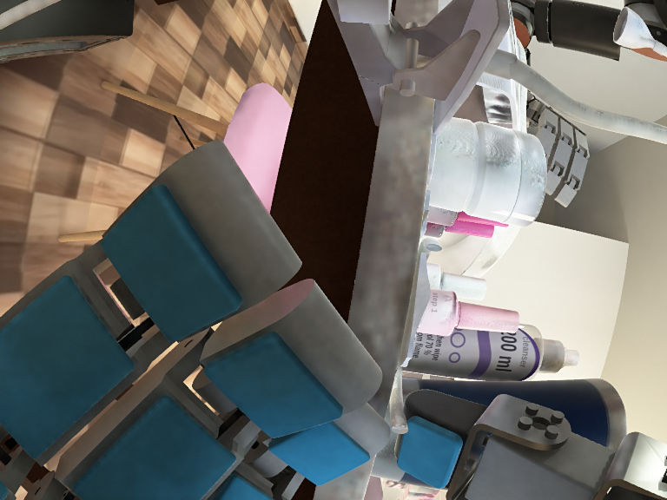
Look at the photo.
The camera is separated from the surface at x=525, y=95 by 0.295 m.
From the viewpoint of this photo, the surface at x=358, y=129 is 0.202 m away.
Seen from the camera, the surface at x=276, y=161 lies further off than the surface at x=516, y=84 by about 0.690 m.
The surface at x=403, y=166 lies at roughly 0.102 m from the camera.
The distance from the camera to the surface at x=302, y=484 minus the distance to the surface at x=303, y=463 comes out to 0.114 m.
A string stretched from the surface at x=403, y=166 to the surface at x=276, y=161 would measure 0.816 m.
